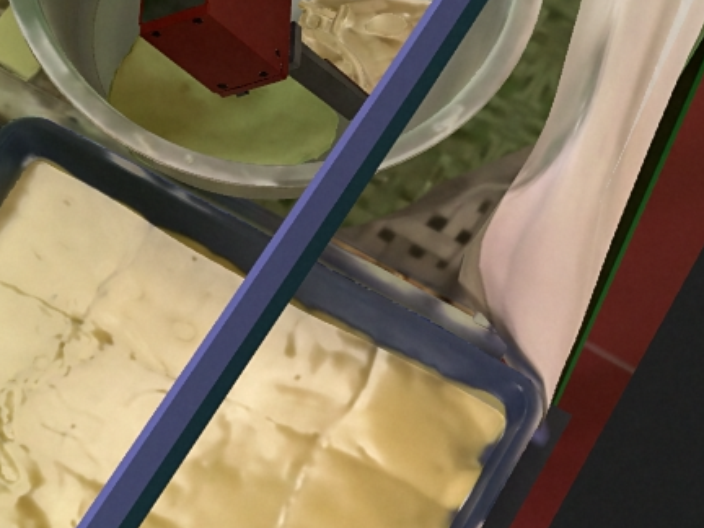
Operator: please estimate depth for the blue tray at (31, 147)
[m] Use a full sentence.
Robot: The blue tray at (31, 147) has a depth from the camera of 1.25 m.
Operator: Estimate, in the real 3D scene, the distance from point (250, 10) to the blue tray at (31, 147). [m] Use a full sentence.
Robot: Point (250, 10) and the blue tray at (31, 147) sit about 0.19 m from each other.
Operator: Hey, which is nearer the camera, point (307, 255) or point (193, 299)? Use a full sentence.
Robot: Comparing point (307, 255) with point (193, 299), the nearer to the camera is point (307, 255).
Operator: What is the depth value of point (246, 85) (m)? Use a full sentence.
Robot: Measured from the camera, point (246, 85) is 1.16 m away.
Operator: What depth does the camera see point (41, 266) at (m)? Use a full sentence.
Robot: The estimated depth of point (41, 266) from the camera is 1.24 m.
